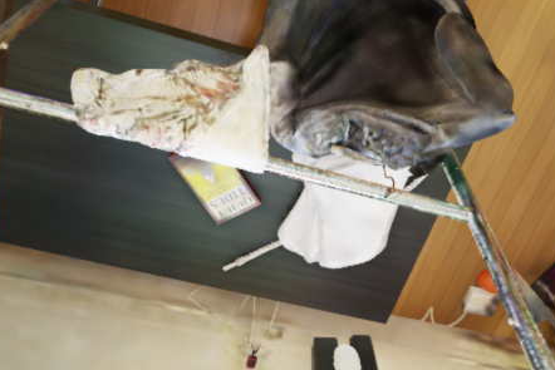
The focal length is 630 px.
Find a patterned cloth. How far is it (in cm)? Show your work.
Pixel: (142, 103)
Edge pixels: (75, 109), (269, 109)
Apparent span = 269 - 75 = 194 px
True span: about 26.0 cm
Depth = focal length * true span / apparent span = 630 * 26.0 / 194 = 84.4 cm
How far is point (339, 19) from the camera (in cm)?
126.4
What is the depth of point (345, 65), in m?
1.15
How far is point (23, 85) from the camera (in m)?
1.19
